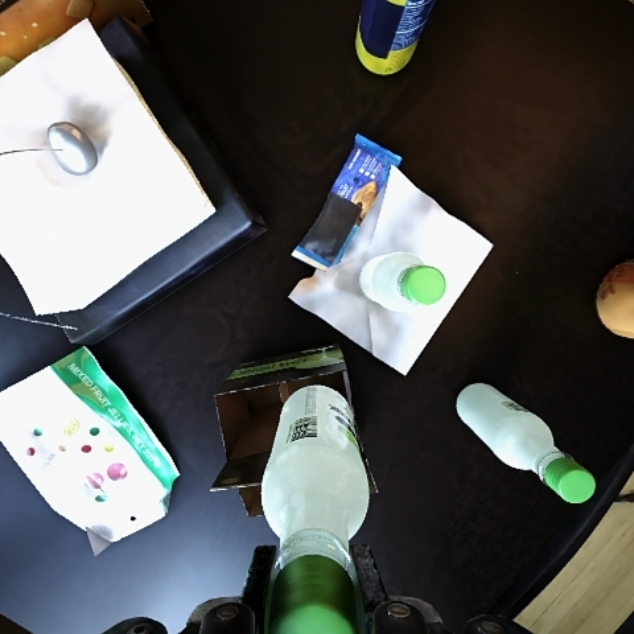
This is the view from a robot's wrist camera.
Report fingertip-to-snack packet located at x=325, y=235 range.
313mm.
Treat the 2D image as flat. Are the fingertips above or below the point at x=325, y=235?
Below.
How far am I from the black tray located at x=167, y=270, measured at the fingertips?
317mm.
